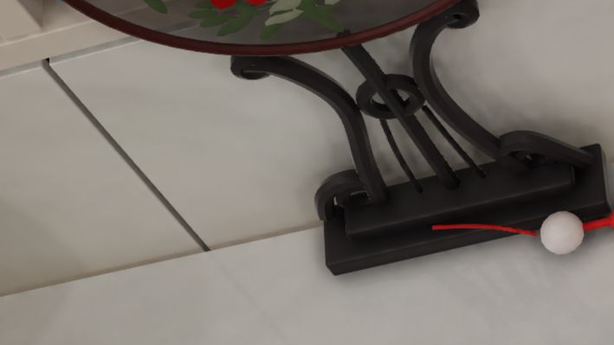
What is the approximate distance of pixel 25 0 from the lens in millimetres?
1187

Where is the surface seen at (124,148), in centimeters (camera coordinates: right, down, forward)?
(-9.2, -1.2, 128.3)

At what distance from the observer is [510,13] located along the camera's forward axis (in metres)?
1.195

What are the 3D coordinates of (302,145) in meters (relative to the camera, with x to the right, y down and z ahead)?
(-0.002, -0.014, 1.286)

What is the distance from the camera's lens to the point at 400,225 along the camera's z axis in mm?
1286

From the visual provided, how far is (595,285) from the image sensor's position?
4.106 ft

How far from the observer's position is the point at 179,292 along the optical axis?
4.409 ft

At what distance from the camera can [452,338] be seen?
1.267 metres

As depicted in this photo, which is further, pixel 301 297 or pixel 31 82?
pixel 301 297

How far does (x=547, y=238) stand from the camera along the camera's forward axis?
1254 millimetres

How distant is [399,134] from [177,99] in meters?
0.116

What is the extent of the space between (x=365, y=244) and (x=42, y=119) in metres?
0.176

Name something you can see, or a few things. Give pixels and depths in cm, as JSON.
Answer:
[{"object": "black fan stand", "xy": [503, 185], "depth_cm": 127.0}]

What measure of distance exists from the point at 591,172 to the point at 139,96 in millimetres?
227

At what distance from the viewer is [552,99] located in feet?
4.124

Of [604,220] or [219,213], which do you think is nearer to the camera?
[604,220]

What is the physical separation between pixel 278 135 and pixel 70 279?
18.1 centimetres
